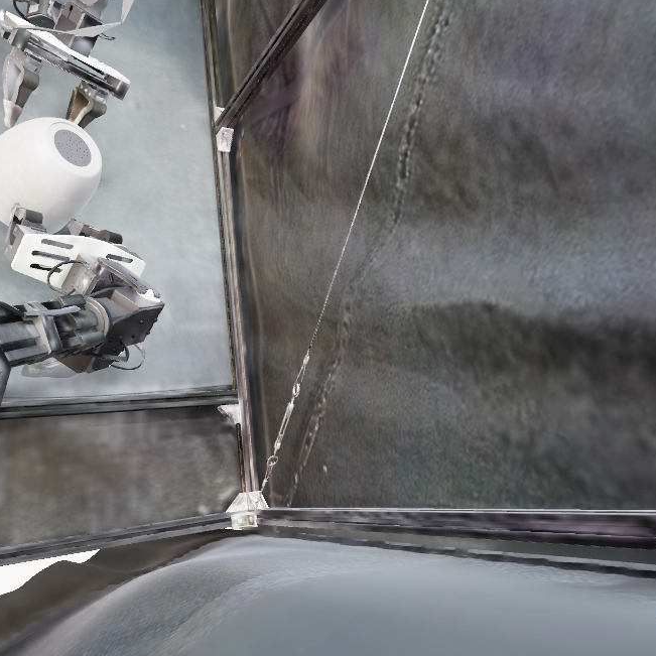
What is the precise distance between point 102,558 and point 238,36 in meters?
0.952

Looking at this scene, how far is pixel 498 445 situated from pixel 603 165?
236 mm

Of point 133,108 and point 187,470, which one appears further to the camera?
point 133,108

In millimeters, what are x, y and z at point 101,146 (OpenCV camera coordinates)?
(-330, -264, 940)

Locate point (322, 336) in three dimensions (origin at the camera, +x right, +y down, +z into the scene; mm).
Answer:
(-6, 10, 785)

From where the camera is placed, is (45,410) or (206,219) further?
(206,219)

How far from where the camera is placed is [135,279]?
0.667 m

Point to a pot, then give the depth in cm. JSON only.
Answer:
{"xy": [61, 160], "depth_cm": 73.9}

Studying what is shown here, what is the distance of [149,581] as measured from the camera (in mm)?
595

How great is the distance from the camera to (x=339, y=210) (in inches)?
30.12

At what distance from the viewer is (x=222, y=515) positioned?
34.75 inches

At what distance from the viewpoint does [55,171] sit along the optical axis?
0.735 m

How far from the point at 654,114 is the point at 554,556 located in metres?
0.318

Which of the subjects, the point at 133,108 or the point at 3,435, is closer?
the point at 3,435

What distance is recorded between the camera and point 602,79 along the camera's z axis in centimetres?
43.6

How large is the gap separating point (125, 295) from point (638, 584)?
1.593 ft

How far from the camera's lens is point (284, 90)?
955 millimetres

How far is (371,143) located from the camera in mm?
688
